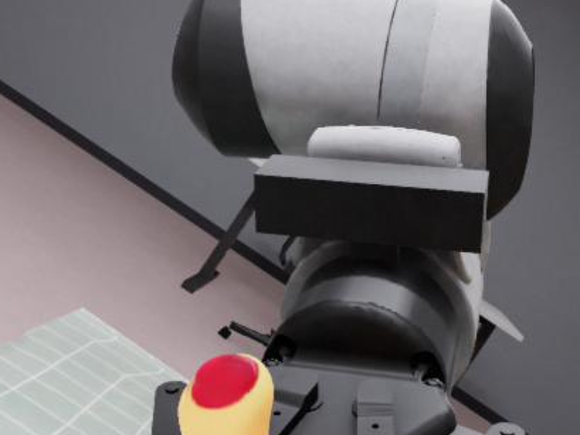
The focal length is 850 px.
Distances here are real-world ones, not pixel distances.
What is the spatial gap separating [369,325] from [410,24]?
14.7 cm

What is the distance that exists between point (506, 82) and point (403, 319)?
130 mm

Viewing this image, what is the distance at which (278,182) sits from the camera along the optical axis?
33.4 centimetres

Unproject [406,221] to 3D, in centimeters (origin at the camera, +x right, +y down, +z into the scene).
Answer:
(4.5, 0.2, 32.5)

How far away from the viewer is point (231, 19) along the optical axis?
401 millimetres

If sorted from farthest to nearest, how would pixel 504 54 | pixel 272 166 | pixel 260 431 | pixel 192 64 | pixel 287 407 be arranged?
pixel 192 64
pixel 504 54
pixel 272 166
pixel 287 407
pixel 260 431

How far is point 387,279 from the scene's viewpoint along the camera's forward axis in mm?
339

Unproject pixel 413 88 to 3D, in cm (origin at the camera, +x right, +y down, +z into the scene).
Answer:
(5.6, -5.9, 38.2)

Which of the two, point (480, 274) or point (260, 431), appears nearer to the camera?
point (260, 431)

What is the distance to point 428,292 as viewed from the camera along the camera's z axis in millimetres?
345

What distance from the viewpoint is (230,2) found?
40.4 centimetres

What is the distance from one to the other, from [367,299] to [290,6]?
0.508 feet

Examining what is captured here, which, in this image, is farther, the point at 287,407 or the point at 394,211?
the point at 394,211

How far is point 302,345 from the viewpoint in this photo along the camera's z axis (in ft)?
1.086

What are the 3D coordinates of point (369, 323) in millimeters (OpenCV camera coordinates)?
(30, 40, 319)

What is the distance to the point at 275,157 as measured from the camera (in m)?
0.353

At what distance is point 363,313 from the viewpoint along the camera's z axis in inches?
12.58

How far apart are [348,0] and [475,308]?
15.5 centimetres

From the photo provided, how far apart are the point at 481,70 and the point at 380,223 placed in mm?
98

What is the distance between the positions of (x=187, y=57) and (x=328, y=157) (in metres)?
0.101

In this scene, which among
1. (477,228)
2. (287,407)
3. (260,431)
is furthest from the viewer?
(477,228)

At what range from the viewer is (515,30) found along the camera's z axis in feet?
1.285

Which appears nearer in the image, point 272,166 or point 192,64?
point 272,166
